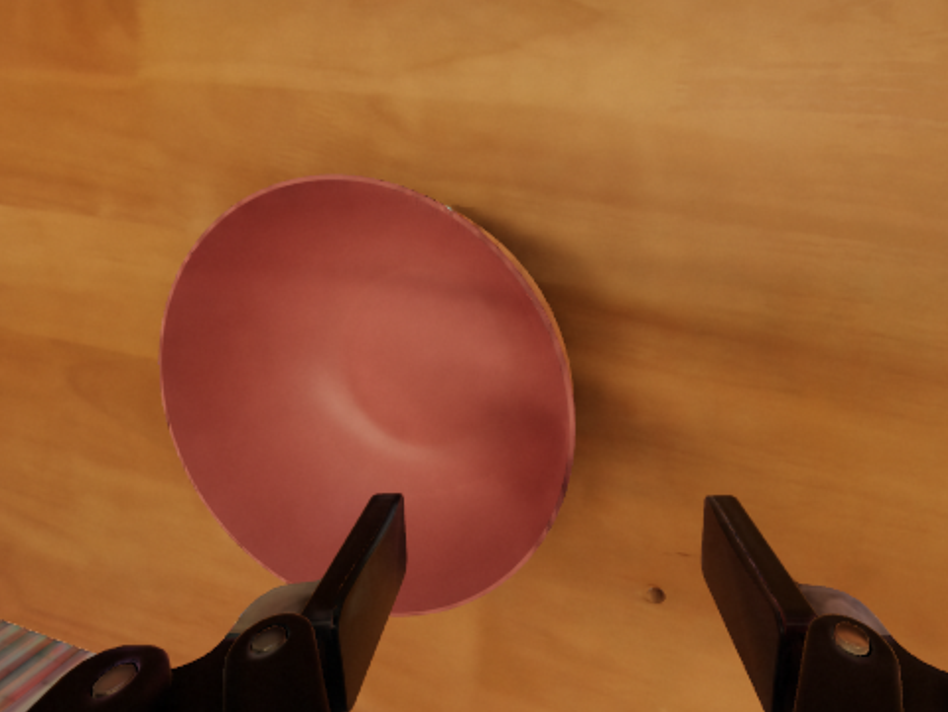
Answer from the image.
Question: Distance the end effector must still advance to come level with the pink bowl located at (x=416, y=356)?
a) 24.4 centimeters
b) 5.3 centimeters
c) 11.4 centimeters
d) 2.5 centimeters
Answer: c

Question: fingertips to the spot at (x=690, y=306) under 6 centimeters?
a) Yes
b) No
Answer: b

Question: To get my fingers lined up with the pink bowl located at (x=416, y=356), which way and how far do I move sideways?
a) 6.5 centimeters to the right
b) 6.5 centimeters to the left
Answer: b

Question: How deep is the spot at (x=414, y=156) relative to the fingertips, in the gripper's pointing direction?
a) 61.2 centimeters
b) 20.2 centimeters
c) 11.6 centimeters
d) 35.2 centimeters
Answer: c

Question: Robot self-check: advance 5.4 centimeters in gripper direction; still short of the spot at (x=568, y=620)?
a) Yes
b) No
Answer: a

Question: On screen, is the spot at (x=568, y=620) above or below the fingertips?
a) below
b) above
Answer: a

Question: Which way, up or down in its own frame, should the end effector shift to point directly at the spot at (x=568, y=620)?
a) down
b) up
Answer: a

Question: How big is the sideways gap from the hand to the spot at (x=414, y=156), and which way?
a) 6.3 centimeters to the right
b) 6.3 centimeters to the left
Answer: b

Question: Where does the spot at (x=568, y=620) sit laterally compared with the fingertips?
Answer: 1.0 centimeters to the right.

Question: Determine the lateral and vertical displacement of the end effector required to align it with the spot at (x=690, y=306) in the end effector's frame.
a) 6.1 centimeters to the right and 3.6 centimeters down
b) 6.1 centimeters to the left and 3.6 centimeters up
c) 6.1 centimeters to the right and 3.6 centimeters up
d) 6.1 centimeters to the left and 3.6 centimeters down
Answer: c

